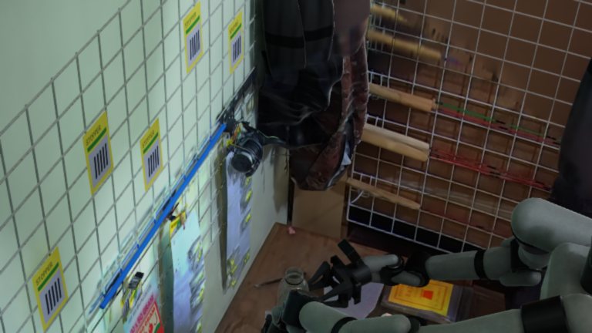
Prompt: Check whether the distance from the camera to the hanging bags seen at 308,83 is below 3 meters. (Y/N)
Response: Y

Prompt: What's the camera's distance to pixel 586,260? Tell me briefly.
Response: Around 1.5 meters.

Prompt: Along the viewing direction, how far away is the black cylinder seen at 239,161? Tell me briefly.
Response: Roughly 1.8 meters from the viewpoint.

